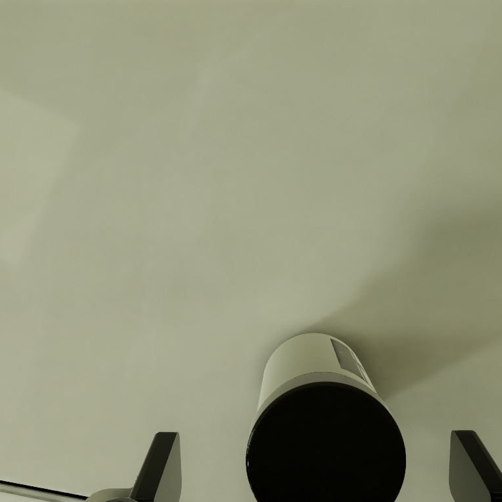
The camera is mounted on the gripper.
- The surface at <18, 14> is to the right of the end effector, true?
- no
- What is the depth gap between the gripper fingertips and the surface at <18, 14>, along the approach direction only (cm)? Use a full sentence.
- Moving straight along its axis, the tool tip reaches the level of the surface at <18, 14> after 8.4 cm.
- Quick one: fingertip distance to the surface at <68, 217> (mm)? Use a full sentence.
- The surface at <68, 217> is located 137 mm from the end effector's fingertips.
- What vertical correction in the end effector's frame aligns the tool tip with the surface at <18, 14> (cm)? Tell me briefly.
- The gripper should go 14.6 cm up.
